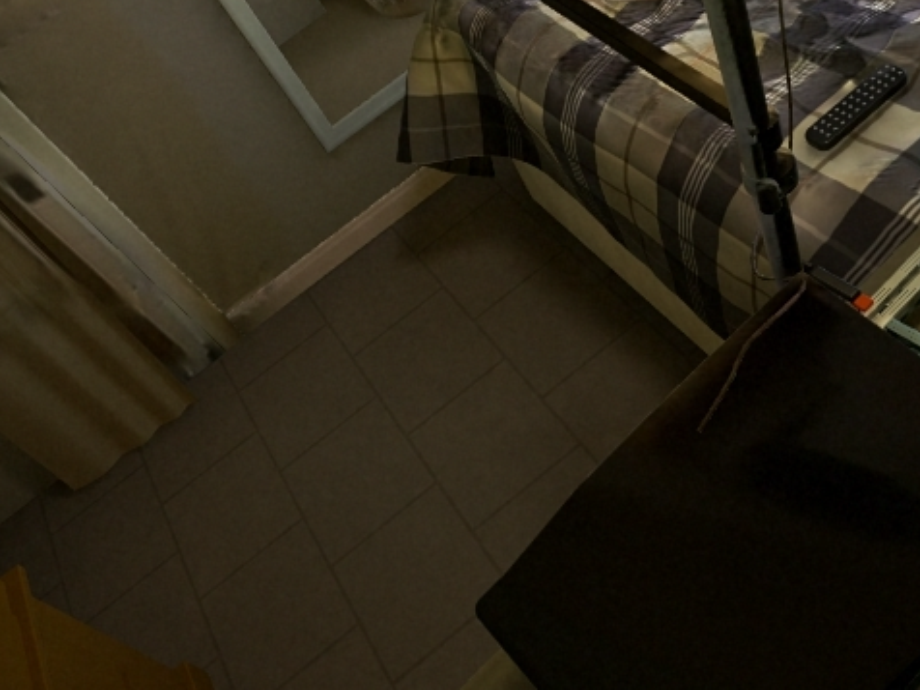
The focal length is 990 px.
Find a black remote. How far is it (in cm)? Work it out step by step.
Pixel: (882, 89)
Edges: (810, 146), (901, 67)
Span in the image = √((901 - 810)² + (146 - 67)²) = 121 px
Physical span ≈ 17.4 cm
Depth = focal length · physical span / span in the image = 990 · 17.4 / 121 = 142.4 cm
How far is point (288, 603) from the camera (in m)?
2.158
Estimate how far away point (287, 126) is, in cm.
247.5
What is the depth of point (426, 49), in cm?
206.1
